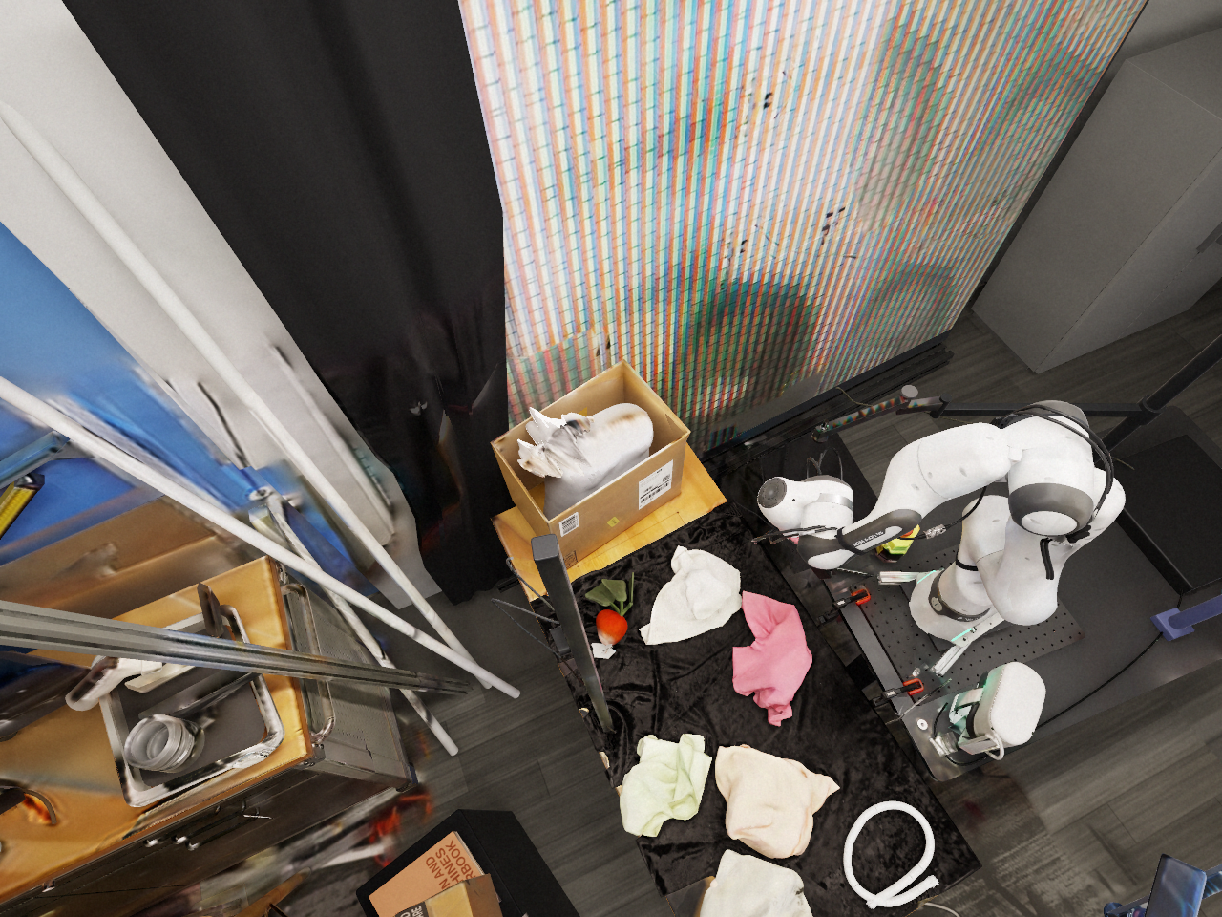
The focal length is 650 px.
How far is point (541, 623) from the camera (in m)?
1.609
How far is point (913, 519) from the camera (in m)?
1.095
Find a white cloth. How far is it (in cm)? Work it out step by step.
Position in the image: (708, 579)
Edge pixels: (679, 640), (717, 557)
Size in the image = sqrt((717 - 679)**2 + (640 - 557)**2) = 91 px
Physical size ~ 23.2 cm
Distance from the camera = focal length * physical size / size in the image = 650 * 23.2 / 91 = 165.7 cm
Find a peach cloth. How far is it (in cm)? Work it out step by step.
Position in the image: (760, 801)
Edge pixels: (743, 842), (783, 758)
Size in the image = sqrt((783 - 743)**2 + (842 - 758)**2) = 93 px
Physical size ~ 18.5 cm
Distance from the camera = focal length * physical size / size in the image = 650 * 18.5 / 93 = 129.3 cm
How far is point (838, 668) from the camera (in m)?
1.527
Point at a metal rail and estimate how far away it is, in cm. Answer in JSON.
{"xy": [208, 650], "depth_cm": 112.8}
